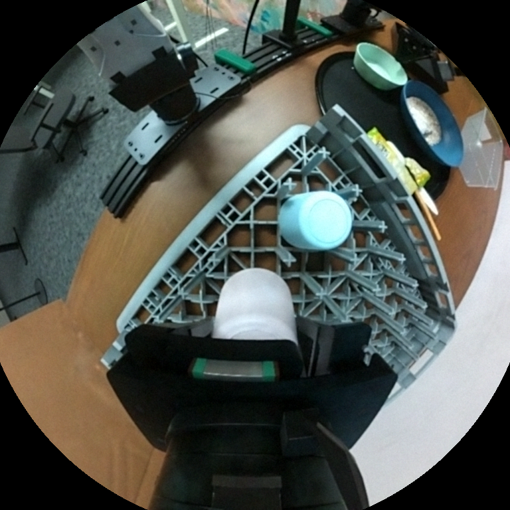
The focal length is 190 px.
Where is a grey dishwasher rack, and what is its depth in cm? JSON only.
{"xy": [339, 138], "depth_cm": 19.3}
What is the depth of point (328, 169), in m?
0.26
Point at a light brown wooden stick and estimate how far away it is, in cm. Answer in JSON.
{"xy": [422, 200], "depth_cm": 23.9}
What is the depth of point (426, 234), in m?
0.17
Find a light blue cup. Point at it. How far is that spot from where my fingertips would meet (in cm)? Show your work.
Where the fingertips would meet: at (255, 322), depth ≈ 14.6 cm
Light blue cup: at (301, 223), depth ≈ 17.2 cm
Forward = object depth - fingertip depth = 17.2 - 14.6 = 2.6 cm
Right of the fingertips ≈ 4.3 cm
Down from the fingertips ≈ -8.4 cm
Total distance = sqrt(forward^2 + right^2 + down^2) = sqrt(2.6^2 + 4.3^2 + (-8.4)^2) = 9.8 cm
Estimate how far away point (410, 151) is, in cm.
24.6
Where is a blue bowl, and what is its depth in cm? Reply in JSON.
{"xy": [443, 157], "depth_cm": 23.0}
